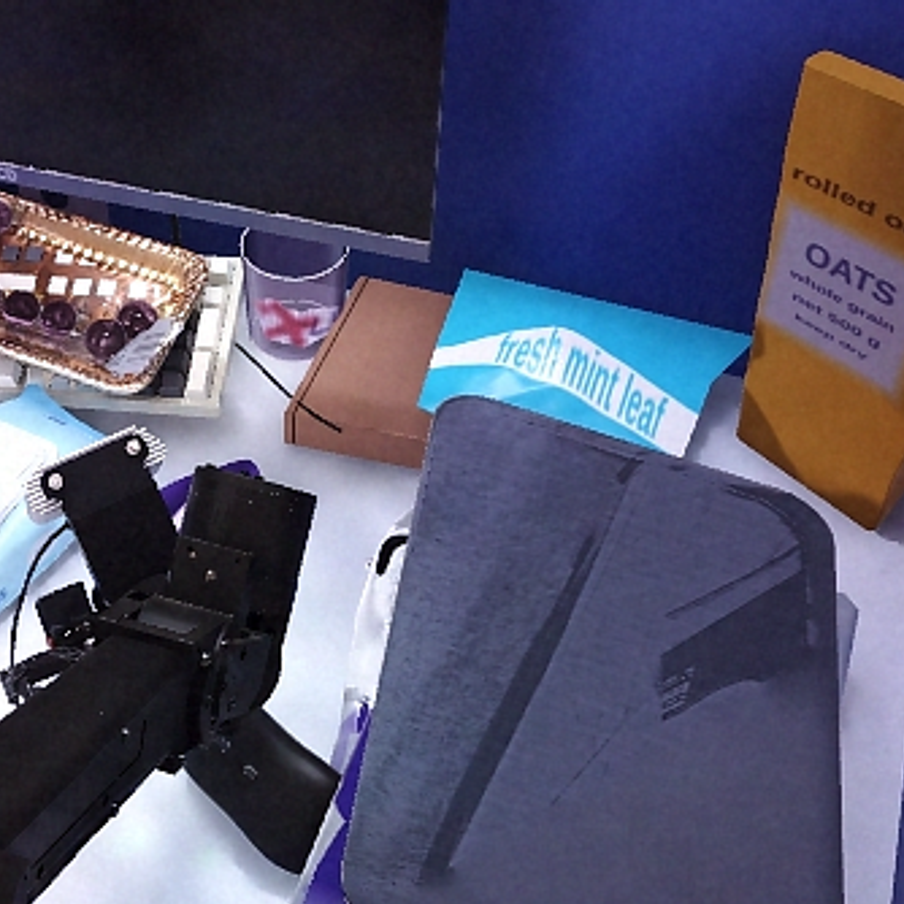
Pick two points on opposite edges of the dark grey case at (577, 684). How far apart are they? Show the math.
True span: about 25.6 cm
Endpoints: (379, 684), (839, 684)
Span in pixels = 839 - 379 = 460 px
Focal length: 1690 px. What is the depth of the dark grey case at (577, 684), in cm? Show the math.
Depth = focal length * true span / span in pixels = 1690 * 25.6 / 460 = 94.1 cm
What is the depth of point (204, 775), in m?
1.015
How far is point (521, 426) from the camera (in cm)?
108.2
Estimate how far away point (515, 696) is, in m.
0.945
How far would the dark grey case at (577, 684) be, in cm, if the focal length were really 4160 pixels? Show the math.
Depth = focal length * true span / span in pixels = 4160 * 25.6 / 460 = 231.5 cm
